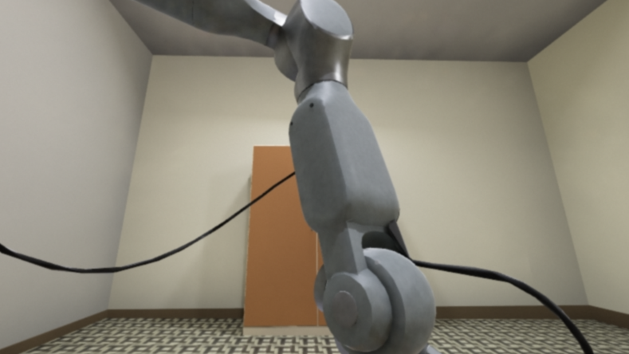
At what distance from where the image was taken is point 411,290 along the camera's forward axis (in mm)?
217

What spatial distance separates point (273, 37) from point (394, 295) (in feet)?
1.227

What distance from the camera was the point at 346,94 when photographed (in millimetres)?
332

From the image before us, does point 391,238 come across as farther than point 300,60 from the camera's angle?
No

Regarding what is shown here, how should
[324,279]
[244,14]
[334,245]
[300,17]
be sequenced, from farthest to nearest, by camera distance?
1. [244,14]
2. [300,17]
3. [324,279]
4. [334,245]

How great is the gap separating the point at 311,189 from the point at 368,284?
0.103 metres

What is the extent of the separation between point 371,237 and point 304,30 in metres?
0.264

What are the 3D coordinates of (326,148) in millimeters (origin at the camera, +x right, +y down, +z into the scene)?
(12, -29, 268)

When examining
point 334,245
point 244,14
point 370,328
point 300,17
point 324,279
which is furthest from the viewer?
point 244,14

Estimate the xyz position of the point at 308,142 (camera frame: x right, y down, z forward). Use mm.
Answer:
(-6, -38, 288)

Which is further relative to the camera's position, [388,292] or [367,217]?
[367,217]

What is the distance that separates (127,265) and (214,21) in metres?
0.319

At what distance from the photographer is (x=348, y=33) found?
1.141 ft

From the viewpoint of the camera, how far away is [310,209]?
26.9 centimetres

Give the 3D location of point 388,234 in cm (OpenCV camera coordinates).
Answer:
(7.7, 5.9, 28.0)

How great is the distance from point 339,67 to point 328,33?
0.043 meters

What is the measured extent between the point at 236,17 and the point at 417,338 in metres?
0.422

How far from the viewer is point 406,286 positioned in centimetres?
21.7

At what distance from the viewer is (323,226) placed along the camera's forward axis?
254 mm

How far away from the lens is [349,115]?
0.304 meters

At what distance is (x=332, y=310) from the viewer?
0.230 m

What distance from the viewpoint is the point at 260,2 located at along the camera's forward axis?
1.259 ft

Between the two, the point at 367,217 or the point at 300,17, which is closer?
the point at 367,217
